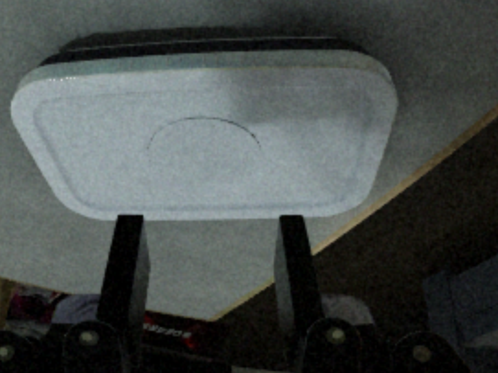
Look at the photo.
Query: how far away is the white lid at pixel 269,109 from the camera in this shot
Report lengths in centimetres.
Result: about 18.5 centimetres
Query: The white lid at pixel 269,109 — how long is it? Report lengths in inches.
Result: about 6.3 inches
